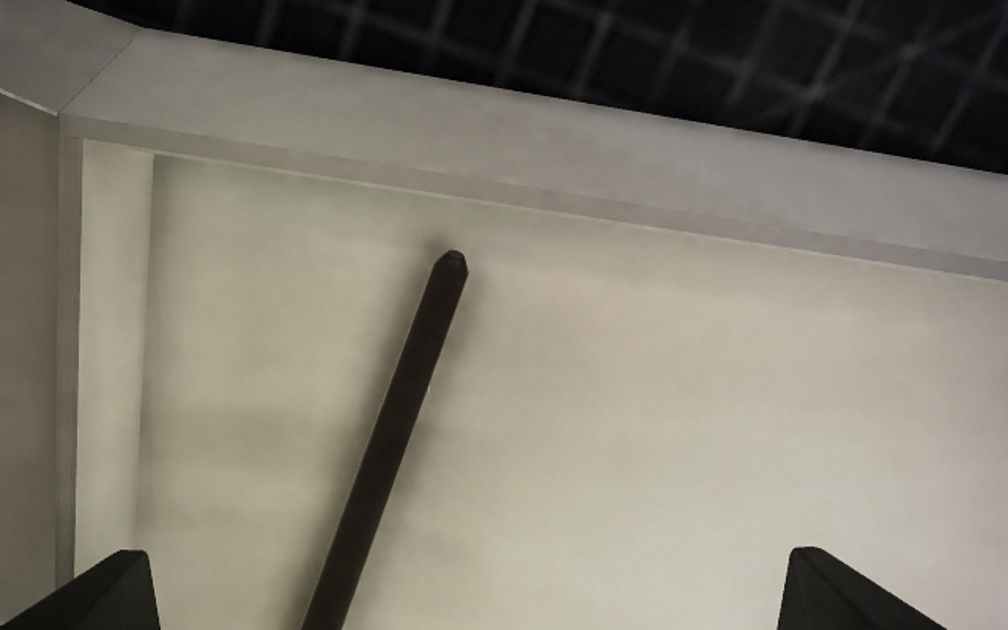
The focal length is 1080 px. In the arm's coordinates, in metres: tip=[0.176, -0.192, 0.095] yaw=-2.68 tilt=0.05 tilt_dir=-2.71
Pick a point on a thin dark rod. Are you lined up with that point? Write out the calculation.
Thin dark rod: pixel (340, 575)
Spot straight below the gripper: (457, 364)
Error right in the image ≈ -0.018 m
Error up in the image ≈ -0.032 m
Image right, in the arm's axes = (cos(yaw), sin(yaw)) = (cos(-2.68), sin(-2.68)) = (-0.895, -0.445)
Image up, in the arm's axes = (-sin(yaw), cos(yaw)) = (0.445, -0.895)
Move = error right × image right + error up × image up = -0.018 × (-0.895, -0.445) + (-0.032) × (0.445, -0.895) = (0.002, 0.037) m
Target = tip + move = (0.176, -0.192) + (0.002, 0.037) = (0.178, -0.155) m
Distance to move = √(0.002² + 0.037²) = 0.037 m
Lined up (within 0.02 m)? 0.037 ≥ 0.02, so no
